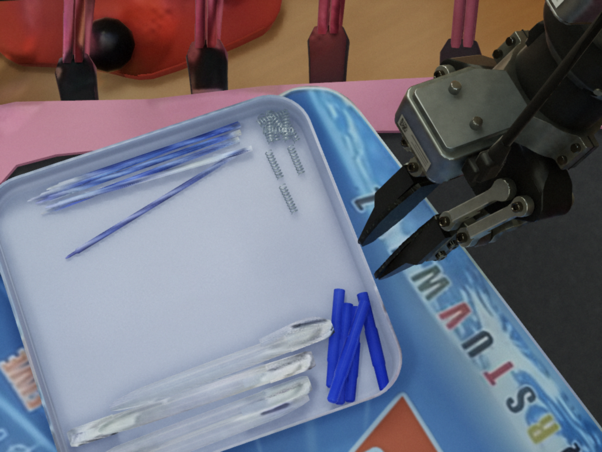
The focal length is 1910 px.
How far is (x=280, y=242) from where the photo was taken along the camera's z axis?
3.484 feet

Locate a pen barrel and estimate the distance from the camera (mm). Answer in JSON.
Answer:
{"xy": [288, 391], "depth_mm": 1018}

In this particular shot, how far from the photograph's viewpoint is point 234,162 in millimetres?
1079

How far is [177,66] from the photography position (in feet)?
5.374

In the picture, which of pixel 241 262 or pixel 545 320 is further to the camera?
pixel 545 320

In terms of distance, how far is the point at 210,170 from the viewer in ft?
3.527

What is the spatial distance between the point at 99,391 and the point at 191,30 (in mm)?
657

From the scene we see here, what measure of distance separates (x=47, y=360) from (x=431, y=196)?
0.360 metres

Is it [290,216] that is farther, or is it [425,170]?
[290,216]

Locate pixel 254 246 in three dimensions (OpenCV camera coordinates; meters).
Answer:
(-0.026, 0.011, 1.062)

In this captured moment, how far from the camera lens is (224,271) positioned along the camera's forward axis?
1057mm

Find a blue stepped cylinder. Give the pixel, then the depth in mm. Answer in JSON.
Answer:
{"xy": [370, 334], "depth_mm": 1037}

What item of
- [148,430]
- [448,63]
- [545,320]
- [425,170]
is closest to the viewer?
[425,170]

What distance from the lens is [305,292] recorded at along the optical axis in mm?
1052

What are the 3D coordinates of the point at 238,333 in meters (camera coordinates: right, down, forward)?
(-0.034, 0.059, 1.045)

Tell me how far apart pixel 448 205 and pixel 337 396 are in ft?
1.023

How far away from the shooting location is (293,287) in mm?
1053

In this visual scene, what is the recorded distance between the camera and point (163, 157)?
3.537 feet

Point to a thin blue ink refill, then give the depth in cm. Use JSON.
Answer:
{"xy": [170, 170], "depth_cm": 107.2}

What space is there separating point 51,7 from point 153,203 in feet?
2.070
